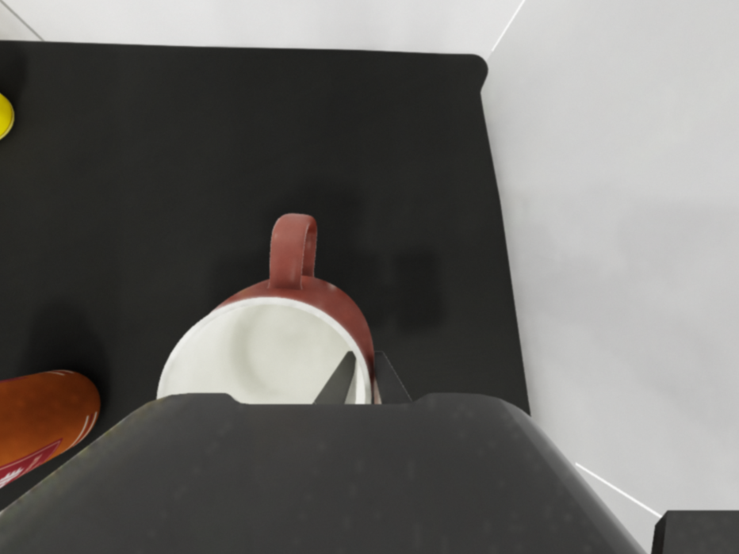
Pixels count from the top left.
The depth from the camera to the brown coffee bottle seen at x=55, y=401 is 19.2 cm.
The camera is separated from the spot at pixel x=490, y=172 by 29.7 cm.
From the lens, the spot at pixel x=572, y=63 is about 22.3 cm away.
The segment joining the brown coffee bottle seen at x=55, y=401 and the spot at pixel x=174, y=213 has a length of 14.7 cm.
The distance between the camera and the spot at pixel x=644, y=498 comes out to 21.8 cm.
